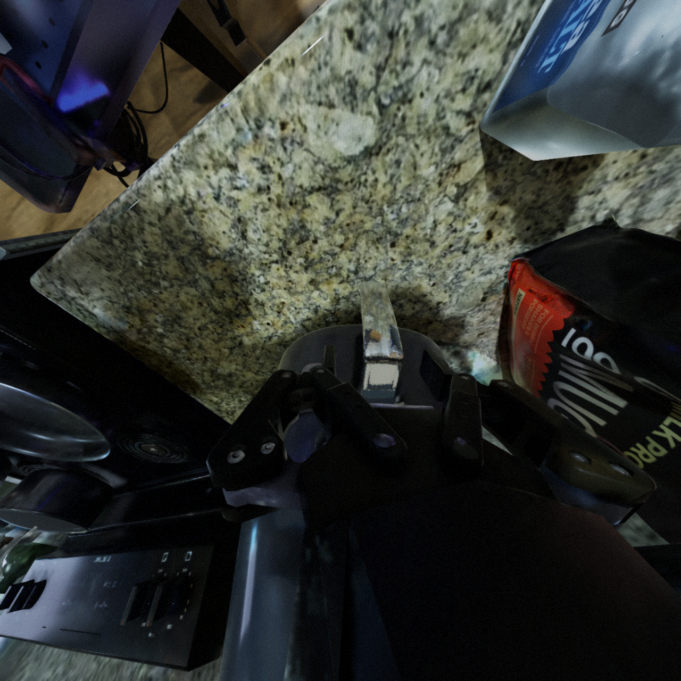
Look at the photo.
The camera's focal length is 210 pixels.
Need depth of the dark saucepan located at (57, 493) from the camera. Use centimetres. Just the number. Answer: 54.0
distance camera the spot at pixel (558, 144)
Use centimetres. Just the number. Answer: 16.2
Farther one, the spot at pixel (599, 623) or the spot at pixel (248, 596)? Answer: spot at pixel (248, 596)
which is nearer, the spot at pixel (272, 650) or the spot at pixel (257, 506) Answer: spot at pixel (257, 506)
